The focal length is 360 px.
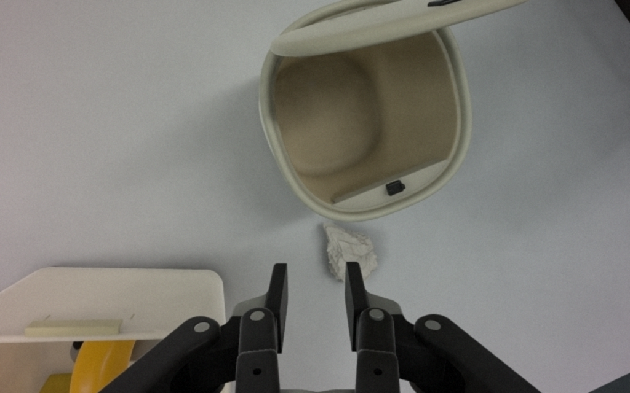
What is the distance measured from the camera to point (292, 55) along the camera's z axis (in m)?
0.14

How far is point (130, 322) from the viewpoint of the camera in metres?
0.24

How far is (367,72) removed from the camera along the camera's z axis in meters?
0.35

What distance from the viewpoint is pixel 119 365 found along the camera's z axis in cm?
28.2

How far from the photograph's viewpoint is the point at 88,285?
289 mm

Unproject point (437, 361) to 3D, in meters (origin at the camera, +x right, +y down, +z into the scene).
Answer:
(0.041, 0.056, 0.121)

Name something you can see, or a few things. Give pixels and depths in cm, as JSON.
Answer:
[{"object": "crumpled paper", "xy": [349, 250], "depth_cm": 35.3}, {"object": "beige trash bin", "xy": [352, 75], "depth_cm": 35.1}]

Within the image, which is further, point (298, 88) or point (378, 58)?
point (298, 88)

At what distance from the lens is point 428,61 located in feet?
0.82

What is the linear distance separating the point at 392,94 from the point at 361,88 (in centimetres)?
4.2

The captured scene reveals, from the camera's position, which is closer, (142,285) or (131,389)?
(131,389)

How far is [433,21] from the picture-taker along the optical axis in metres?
0.12

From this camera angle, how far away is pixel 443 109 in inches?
10.10

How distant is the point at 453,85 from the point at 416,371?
0.18 metres

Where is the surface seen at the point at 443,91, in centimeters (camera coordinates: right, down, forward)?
(8.9, -7.3, 25.0)

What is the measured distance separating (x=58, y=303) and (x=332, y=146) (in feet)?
0.84

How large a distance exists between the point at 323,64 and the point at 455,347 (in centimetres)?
29.0

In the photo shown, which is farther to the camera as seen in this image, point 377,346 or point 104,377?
point 104,377
